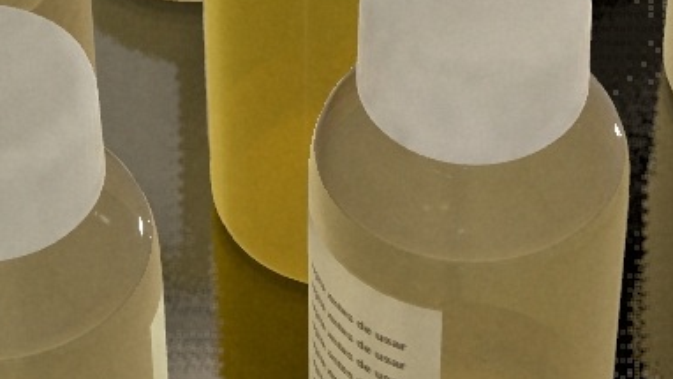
What's the depth to point (170,48) (centimeters)? No need to be exact. Answer: 60
depth of point (363,90)
Answer in centimeters. No need to be exact. Answer: 48
From where the camera sits, does point (643,164) lie nearer than point (434,330)? Answer: nope
How far apart are point (170,48) and point (6,16) in real space, point to point (centimeters)? No need to be exact. Answer: 13
Find the depth of point (471,4). Answer in centimeters. No need to be exact. Answer: 47
Let me know the depth of point (365,358). Answer in centimeters. No need to be exact. Answer: 50
Please tell me the depth of point (6,16) as seen from the camera. Answer in centimeters. No need to be exact. Answer: 47
